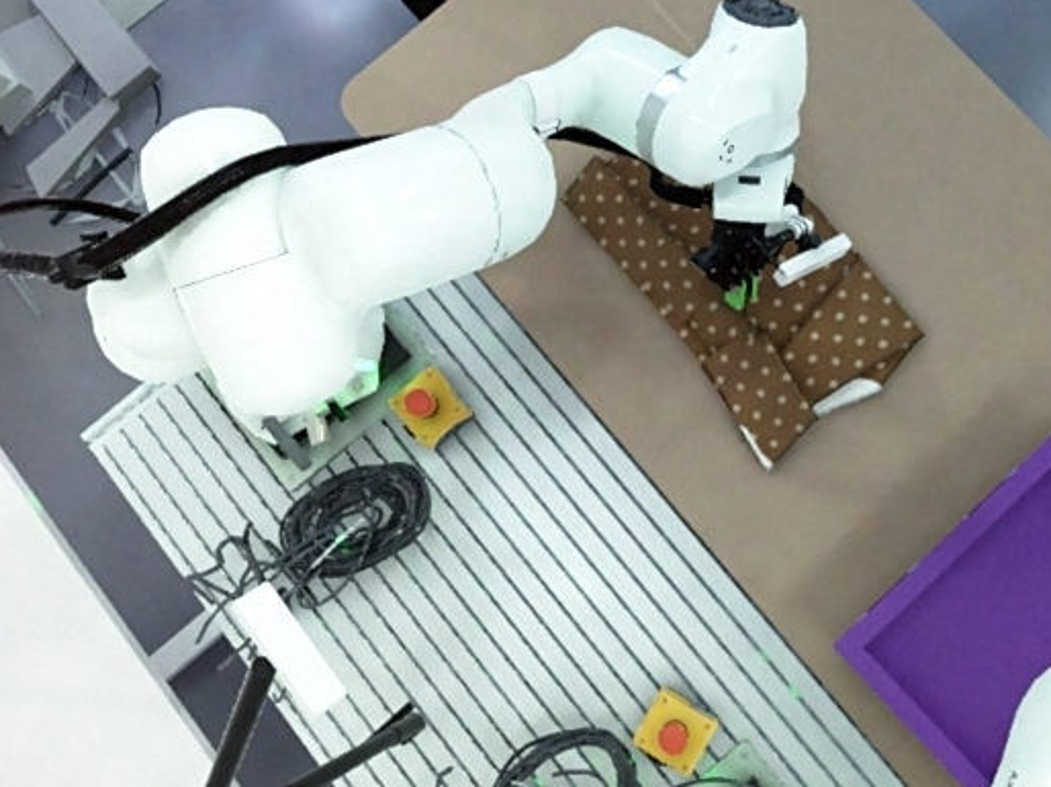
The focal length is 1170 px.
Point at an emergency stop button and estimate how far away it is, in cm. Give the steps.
Pixel: (659, 736)
Edges: (658, 762), (693, 701)
Apparent size = √((693 − 658)² + (762 − 701)²) = 70 px
Actual size ≈ 7.8 cm
Depth = focal length × actual size / apparent size = 1170 × 7.8 / 70 = 130.4 cm
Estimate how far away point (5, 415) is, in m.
2.296
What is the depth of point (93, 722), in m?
1.408
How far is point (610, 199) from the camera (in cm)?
133.1
